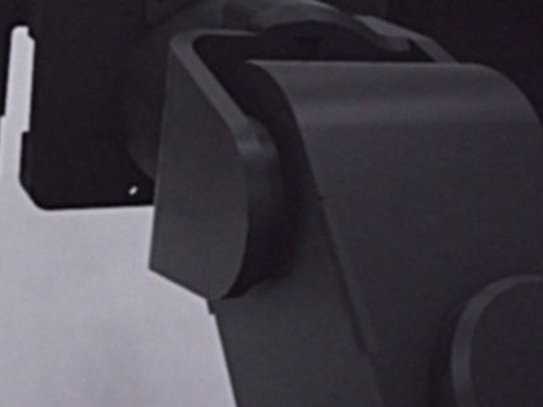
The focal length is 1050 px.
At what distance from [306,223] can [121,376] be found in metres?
0.24

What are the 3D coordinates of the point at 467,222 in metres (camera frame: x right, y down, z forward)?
(0.037, 0.003, 0.201)

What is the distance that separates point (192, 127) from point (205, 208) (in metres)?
0.02

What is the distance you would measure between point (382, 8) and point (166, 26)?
97 millimetres

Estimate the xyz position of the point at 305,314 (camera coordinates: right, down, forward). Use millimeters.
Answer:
(6, 20, 197)

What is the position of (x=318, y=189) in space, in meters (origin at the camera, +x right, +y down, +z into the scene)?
(0.008, -0.002, 0.190)

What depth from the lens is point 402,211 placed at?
196mm

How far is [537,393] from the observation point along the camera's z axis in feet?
0.57

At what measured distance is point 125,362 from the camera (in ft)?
1.38

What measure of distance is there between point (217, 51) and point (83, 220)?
0.25 meters

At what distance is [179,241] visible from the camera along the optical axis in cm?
22.7

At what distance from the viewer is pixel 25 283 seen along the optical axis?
1.426ft

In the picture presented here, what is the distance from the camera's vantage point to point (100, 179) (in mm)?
291

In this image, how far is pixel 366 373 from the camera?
0.588 feet

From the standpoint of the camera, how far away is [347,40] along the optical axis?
0.826 feet

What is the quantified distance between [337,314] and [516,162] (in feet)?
0.18

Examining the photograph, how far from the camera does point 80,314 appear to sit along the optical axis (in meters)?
0.43

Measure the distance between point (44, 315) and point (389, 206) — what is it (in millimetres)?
260
